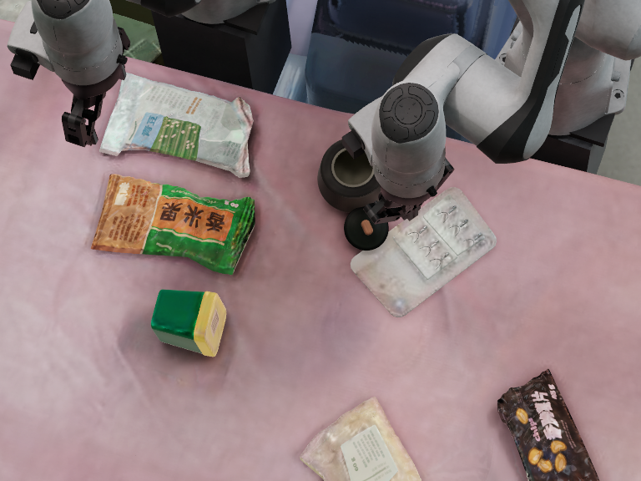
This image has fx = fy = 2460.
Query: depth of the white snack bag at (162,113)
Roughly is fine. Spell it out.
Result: three hundred thirty-two centimetres
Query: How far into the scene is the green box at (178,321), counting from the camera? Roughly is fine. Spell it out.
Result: three hundred seventeen centimetres
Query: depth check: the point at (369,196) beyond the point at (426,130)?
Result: yes
